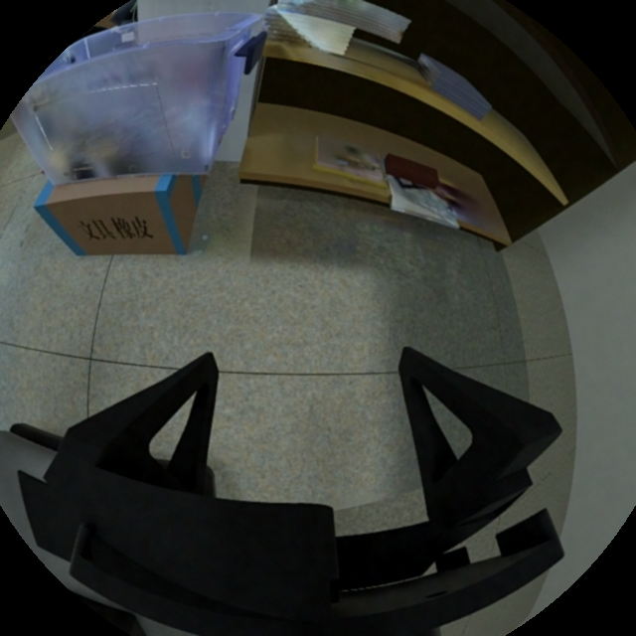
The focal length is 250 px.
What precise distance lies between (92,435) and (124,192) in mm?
431

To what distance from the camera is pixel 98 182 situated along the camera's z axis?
28.3 centimetres

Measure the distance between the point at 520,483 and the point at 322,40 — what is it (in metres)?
0.557

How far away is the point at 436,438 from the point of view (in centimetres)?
9.0

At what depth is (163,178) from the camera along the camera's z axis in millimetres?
319

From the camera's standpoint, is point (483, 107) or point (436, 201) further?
point (436, 201)

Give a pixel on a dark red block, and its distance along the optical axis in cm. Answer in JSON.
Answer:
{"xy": [417, 177], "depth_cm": 58.9}

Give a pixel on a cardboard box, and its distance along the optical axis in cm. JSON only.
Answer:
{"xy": [151, 223], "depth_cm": 38.3}

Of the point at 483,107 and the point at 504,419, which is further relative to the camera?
the point at 483,107

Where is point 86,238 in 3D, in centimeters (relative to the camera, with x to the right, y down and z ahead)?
(-50.6, -17.3, 37.4)

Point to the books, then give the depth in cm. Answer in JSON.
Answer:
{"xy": [334, 149], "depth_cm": 58.5}

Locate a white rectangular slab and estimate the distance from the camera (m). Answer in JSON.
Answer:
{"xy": [396, 199], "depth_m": 0.600}

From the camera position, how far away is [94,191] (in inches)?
10.92

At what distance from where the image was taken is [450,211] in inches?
26.23

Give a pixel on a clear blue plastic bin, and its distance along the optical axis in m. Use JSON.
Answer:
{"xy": [120, 116], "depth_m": 0.188}

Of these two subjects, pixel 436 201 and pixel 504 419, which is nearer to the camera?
pixel 504 419

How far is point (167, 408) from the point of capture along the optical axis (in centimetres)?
6.8

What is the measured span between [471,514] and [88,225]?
0.630 meters

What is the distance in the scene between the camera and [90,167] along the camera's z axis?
0.816 feet

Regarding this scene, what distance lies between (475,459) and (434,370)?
0.036 metres

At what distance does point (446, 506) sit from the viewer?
0.066 m

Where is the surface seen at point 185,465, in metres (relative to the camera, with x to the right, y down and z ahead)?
(-0.054, 0.060, 0.081)
